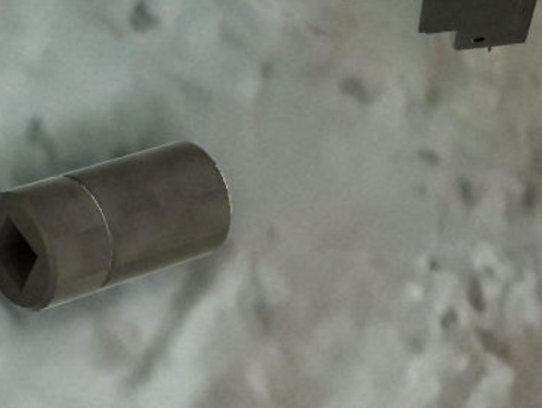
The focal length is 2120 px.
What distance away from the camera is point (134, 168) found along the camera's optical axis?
1.275 ft

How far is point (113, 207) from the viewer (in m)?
0.380

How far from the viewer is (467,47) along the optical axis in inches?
15.24

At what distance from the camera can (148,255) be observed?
38.6cm

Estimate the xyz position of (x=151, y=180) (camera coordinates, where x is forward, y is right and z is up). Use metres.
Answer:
(0.388, -0.022, 0.004)

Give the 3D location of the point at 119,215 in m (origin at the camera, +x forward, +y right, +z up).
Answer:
(0.380, -0.027, -0.002)

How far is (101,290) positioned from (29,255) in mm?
14

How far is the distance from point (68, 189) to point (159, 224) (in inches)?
0.72

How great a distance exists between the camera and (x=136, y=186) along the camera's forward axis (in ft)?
1.264

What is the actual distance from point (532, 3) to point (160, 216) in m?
0.077

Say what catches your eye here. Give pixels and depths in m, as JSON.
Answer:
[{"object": "dark socket", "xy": [99, 237], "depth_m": 0.377}]

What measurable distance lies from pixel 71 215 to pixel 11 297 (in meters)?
0.021

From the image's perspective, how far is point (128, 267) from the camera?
38.4 cm

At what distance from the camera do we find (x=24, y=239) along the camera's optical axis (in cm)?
38.8

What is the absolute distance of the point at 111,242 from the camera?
379mm
